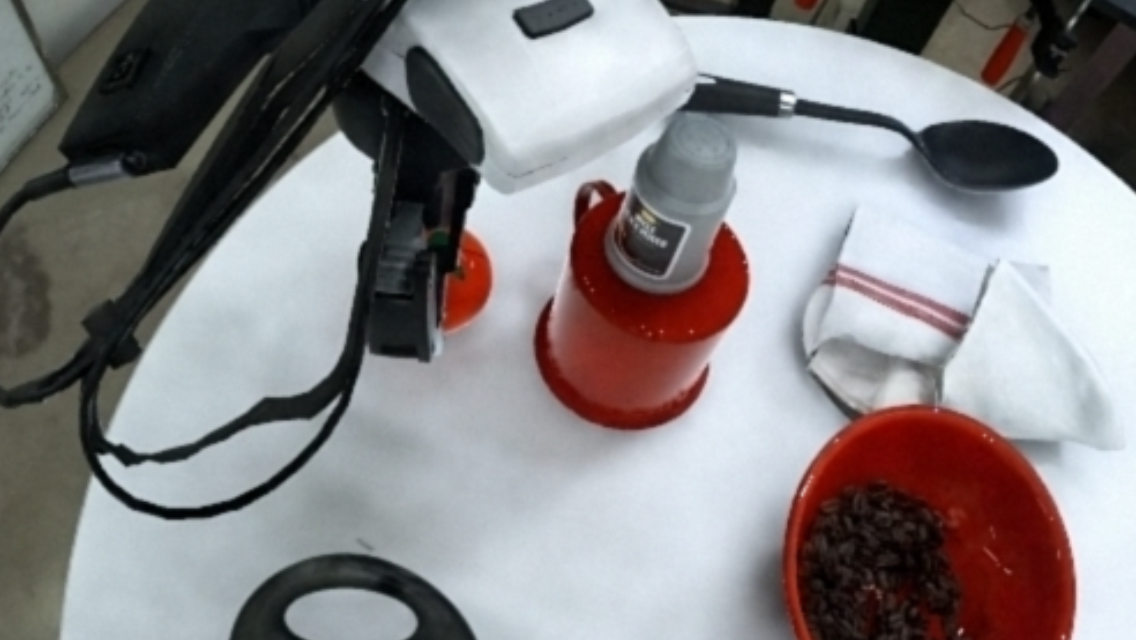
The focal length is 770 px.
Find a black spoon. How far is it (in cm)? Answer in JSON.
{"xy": [961, 149], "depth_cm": 52.1}
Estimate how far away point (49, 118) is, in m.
1.20
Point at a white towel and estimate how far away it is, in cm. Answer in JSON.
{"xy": [880, 280], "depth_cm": 41.4}
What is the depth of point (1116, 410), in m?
0.39
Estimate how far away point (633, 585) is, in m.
0.34
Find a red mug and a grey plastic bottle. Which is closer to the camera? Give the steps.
Red mug: at (580, 345), depth ≈ 33.6 cm
Grey plastic bottle: at (675, 216), depth ≈ 27.5 cm
Depths: 27.5 < 33.6
Closer to the camera: grey plastic bottle
